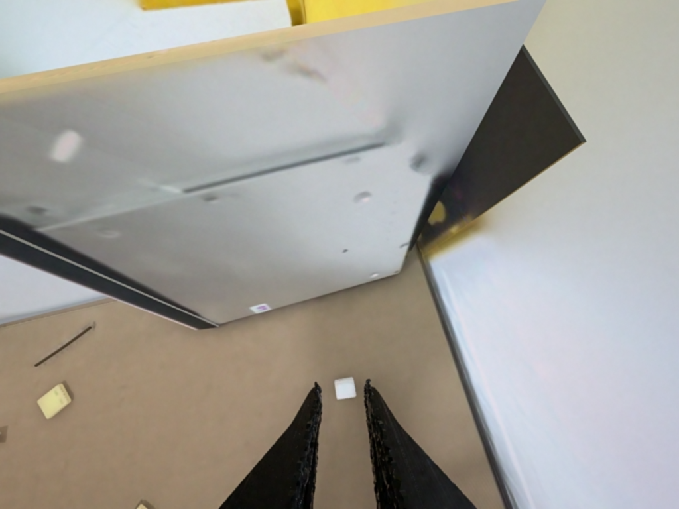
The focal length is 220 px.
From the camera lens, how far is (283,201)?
0.077m

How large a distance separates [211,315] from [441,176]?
143 millimetres

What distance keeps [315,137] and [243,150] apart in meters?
0.019

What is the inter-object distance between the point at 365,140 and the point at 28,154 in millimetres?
78

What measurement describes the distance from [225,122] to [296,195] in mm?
29

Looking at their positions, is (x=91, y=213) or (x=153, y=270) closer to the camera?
(x=91, y=213)

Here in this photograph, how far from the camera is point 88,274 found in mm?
80

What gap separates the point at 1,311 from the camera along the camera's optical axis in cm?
13.2

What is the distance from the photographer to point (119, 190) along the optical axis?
2.34 inches

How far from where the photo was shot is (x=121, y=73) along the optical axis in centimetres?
4.2

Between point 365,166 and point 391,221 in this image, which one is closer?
point 365,166

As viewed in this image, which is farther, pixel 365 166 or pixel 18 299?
pixel 18 299

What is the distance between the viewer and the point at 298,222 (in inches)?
3.46

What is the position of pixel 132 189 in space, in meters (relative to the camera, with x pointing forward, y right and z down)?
(0.060, -0.056, -0.017)

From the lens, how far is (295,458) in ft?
0.237

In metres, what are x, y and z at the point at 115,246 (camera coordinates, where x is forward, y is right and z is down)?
(0.074, -0.074, -0.003)

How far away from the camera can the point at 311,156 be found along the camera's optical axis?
6.6cm
